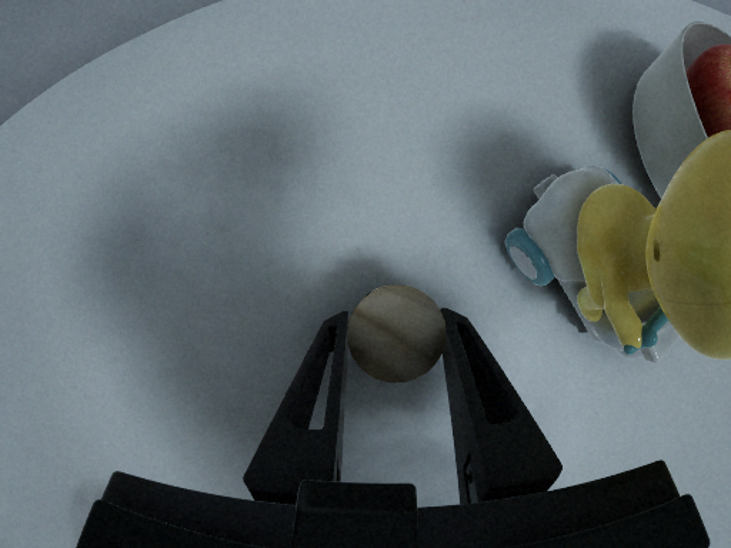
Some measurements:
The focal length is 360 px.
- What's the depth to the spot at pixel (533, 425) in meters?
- 0.069 m.
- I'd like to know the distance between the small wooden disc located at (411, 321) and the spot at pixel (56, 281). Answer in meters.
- 0.201 m.
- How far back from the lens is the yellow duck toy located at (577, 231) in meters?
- 0.107 m.
